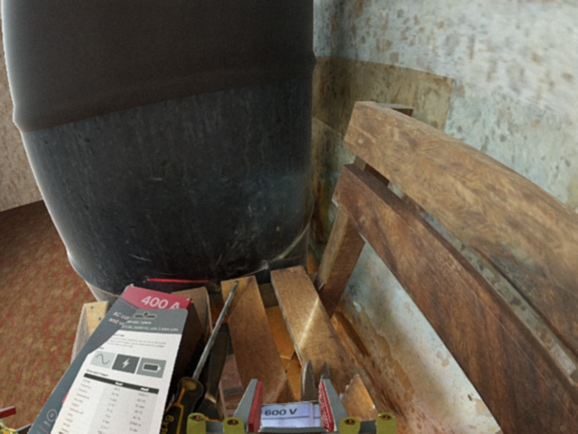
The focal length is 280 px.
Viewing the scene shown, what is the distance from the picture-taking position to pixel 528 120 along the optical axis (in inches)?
7.10

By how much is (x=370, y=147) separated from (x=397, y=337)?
0.36 metres

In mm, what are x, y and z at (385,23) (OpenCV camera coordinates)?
(149, -300, 344)

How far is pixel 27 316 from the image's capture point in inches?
42.70

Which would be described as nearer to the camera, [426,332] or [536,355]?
[536,355]

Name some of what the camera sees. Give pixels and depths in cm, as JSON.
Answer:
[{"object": "paintbrush", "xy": [220, 343], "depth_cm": 31.3}]

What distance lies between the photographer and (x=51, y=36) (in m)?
0.18

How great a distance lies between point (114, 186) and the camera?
11.50 inches

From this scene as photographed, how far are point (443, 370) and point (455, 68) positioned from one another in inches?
16.28

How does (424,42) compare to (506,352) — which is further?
(424,42)

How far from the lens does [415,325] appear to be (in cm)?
40.1

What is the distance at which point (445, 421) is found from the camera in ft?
1.04

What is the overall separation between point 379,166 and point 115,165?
0.29m

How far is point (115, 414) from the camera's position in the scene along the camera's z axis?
169 mm

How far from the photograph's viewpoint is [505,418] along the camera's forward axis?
114 millimetres

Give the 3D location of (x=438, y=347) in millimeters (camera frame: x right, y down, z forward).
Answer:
(225, 196, 347)

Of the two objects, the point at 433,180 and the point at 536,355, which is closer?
the point at 536,355

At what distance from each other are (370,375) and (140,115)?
2.234 feet
